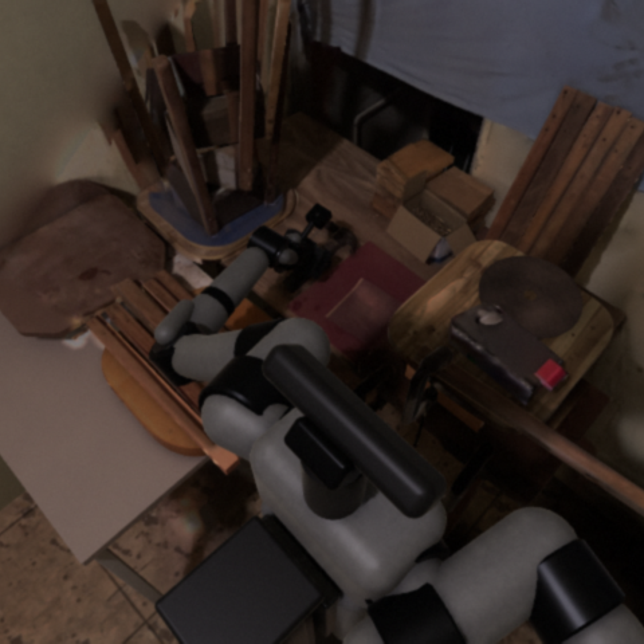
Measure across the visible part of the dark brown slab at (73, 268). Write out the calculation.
Physical size: about 35.2 cm
Edge pixels: (1, 311), (147, 225)
Size in pixels = sqrt((147 - 1)^2 + (311 - 225)^2) = 169 px
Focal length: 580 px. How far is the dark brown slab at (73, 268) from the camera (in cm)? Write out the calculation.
Distance from the camera = focal length * physical size / size in pixels = 580 * 35.2 / 169 = 120.8 cm
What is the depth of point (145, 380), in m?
1.12
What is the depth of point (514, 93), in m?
1.17
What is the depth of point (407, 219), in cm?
133.2
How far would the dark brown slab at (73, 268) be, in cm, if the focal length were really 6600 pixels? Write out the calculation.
Distance from the camera = focal length * physical size / size in pixels = 6600 * 35.2 / 169 = 1374.7 cm
